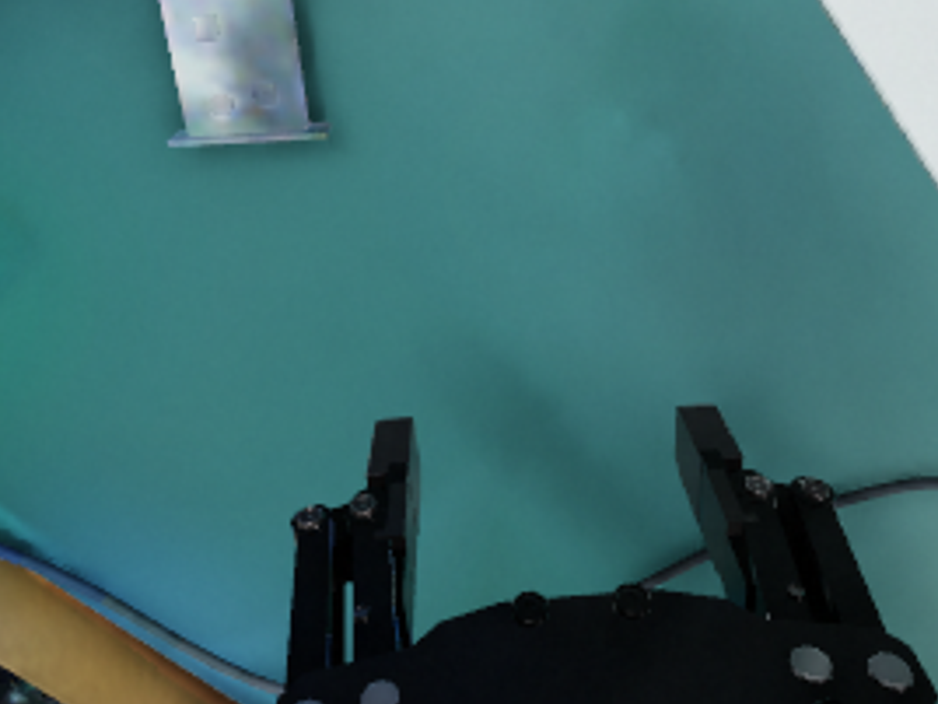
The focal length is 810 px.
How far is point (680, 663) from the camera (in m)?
0.12
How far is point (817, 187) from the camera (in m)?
0.25
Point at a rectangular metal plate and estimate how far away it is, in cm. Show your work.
Location: (225, 71)
Opposite edges: (164, 31), (293, 9)
Span in pixels = sqrt((293 - 164)**2 + (31 - 9)**2) = 131 px
Real span ~ 3.5 cm
Distance from the camera = focal length * real span / span in pixels = 810 * 3.5 / 131 = 21.6 cm
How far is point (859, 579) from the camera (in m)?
0.13
